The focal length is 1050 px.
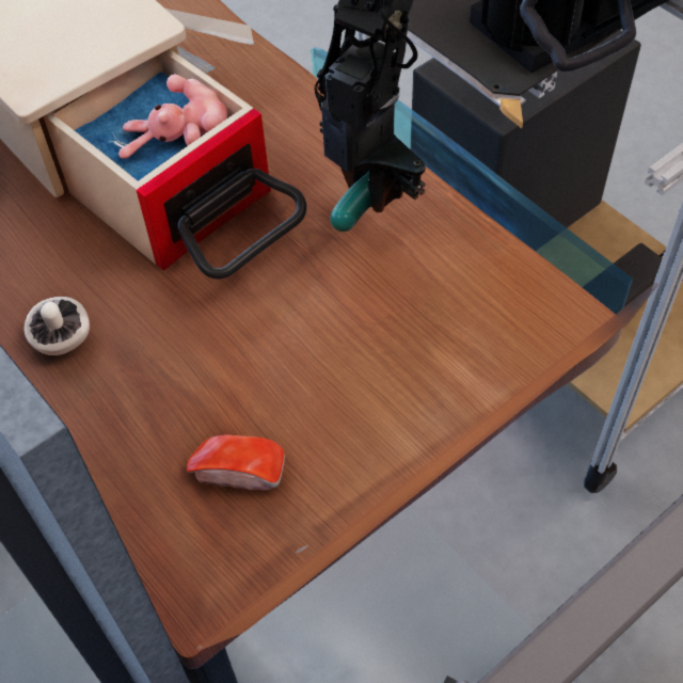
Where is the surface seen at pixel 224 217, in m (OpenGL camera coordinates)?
(-0.093, 0.099, -0.835)

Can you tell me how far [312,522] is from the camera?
2.260 ft

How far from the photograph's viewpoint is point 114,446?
0.726 metres

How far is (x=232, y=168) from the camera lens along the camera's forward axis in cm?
79.6

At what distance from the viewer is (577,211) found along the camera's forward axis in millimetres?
1526

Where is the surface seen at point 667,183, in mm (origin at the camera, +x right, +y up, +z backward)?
(274, 133, -882)

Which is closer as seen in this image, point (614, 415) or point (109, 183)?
point (109, 183)

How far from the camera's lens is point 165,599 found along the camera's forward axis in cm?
66.2

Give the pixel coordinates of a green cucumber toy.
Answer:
(350,216)

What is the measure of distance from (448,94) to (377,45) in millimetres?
601

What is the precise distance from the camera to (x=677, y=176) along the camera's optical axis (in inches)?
34.93

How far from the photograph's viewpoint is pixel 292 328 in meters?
0.779

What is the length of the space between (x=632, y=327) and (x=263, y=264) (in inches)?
30.58

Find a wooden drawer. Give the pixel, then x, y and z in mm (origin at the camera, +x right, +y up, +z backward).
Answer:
(205,179), at (-102, 121, -783)

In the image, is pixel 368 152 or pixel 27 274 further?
pixel 27 274

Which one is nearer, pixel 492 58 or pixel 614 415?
pixel 492 58

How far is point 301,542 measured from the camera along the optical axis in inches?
26.81

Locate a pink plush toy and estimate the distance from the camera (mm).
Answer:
(159, 123), 788 mm

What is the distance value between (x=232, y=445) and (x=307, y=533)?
0.076m

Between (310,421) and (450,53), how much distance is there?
0.391m
